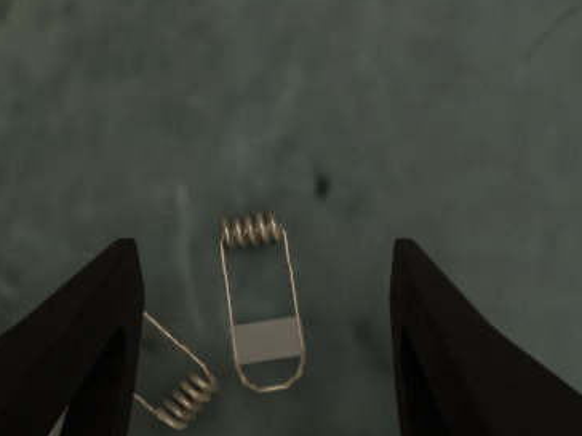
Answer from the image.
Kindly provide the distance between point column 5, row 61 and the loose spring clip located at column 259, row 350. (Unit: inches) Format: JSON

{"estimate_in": 3.6}

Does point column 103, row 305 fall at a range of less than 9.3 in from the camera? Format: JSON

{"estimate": true}

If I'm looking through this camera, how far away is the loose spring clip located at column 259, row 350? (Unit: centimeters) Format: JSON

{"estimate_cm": 16.7}

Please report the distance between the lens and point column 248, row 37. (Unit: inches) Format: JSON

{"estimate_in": 6.8}

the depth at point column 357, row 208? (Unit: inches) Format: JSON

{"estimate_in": 6.8}

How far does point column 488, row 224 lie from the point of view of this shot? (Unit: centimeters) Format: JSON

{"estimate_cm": 17.1}

